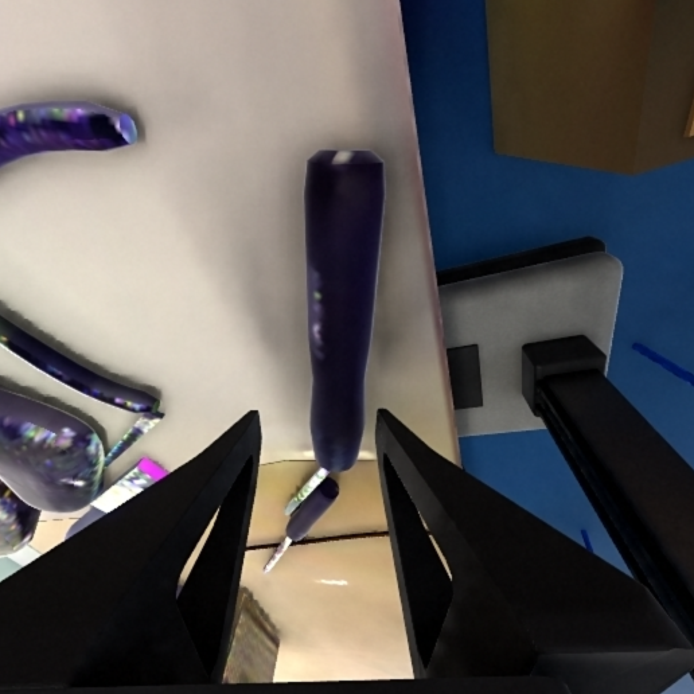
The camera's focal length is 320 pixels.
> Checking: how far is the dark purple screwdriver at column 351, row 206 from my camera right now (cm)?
7.7cm from the camera.
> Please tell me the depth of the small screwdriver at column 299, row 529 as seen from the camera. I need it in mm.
Estimated at 184mm.
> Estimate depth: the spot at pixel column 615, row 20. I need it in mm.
Looks like 318mm.
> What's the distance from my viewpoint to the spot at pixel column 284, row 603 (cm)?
I'd estimate 28.5cm.
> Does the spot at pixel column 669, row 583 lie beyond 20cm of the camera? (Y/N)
Y
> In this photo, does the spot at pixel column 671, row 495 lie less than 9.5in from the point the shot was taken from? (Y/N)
N
